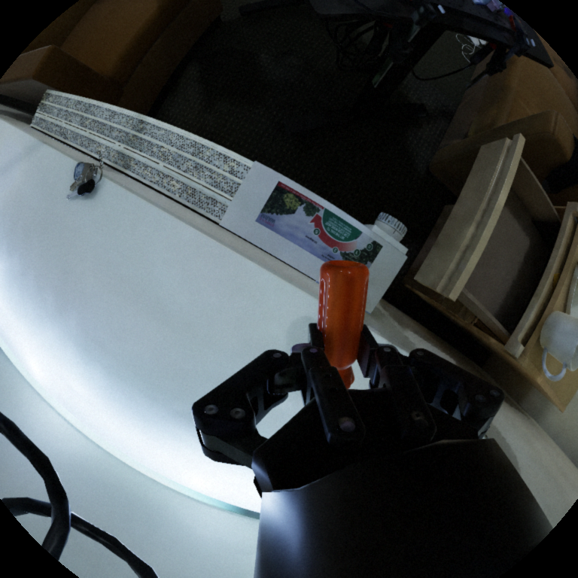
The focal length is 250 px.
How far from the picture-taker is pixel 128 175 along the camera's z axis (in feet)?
1.193

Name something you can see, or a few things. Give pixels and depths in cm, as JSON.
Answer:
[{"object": "white cup", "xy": [562, 331], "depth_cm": 23.0}]

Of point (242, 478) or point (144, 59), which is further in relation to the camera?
point (144, 59)

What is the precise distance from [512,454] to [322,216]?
436 mm

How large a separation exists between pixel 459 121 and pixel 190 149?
40.73 inches

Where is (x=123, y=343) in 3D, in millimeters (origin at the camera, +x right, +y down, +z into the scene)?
(-213, 70, 260)

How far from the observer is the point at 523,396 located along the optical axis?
67.3 cm

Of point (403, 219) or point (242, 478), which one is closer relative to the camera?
point (242, 478)

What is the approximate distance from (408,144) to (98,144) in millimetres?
1098

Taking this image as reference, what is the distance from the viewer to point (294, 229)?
1.254 feet

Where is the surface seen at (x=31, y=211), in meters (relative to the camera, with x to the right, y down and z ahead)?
(-0.394, -0.119, 0.212)

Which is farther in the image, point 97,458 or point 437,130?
point 437,130

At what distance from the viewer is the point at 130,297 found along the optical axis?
0.243m

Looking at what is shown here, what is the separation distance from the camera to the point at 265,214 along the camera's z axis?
0.377 meters

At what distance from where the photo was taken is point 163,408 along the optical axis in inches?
11.28

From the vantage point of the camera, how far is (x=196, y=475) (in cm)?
33.2

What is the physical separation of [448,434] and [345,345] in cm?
8.8

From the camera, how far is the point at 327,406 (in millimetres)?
76
